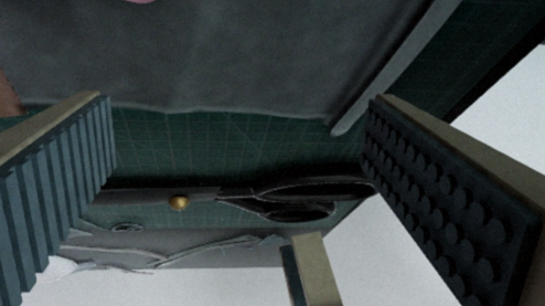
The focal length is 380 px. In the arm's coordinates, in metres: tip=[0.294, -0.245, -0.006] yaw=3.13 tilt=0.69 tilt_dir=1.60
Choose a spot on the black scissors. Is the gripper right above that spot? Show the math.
Black scissors: at (290, 198)
Spot straight below the gripper: (234, 12)
Error right in the picture ≈ 0.037 m
Error up in the picture ≈ -0.147 m
Picture right, in the arm's axes = (cos(yaw), sin(yaw)) = (cos(3.13), sin(3.13)) = (-1.000, 0.012)
Picture up, in the arm's axes = (-sin(yaw), cos(yaw)) = (-0.012, -1.000)
Move = error right × picture right + error up × picture up = 0.037 × (-1.000, 0.012) + (-0.147) × (-0.012, -1.000) = (-0.035, 0.147) m
New position = tip + move = (0.294, -0.245) + (-0.035, 0.147) = (0.259, -0.098) m
Length of the move = √((-0.035)² + 0.147²) = 0.151 m
Lined up (within 0.02 m)? 0.151 ≥ 0.02, so no
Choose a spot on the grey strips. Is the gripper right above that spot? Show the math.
Grey strips: at (194, 250)
Spot straight below the gripper: (234, 12)
Error right in the picture ≈ -0.041 m
Error up in the picture ≈ -0.330 m
Picture right, in the arm's axes = (cos(yaw), sin(yaw)) = (cos(3.13), sin(3.13)) = (-1.000, 0.012)
Picture up, in the arm's axes = (-sin(yaw), cos(yaw)) = (-0.012, -1.000)
Move = error right × picture right + error up × picture up = -0.041 × (-1.000, 0.012) + (-0.330) × (-0.012, -1.000) = (0.045, 0.330) m
New position = tip + move = (0.294, -0.245) + (0.045, 0.330) = (0.339, 0.085) m
Length of the move = √(0.045² + 0.330²) = 0.333 m
Lined up (within 0.02 m)? 0.333 ≥ 0.02, so no
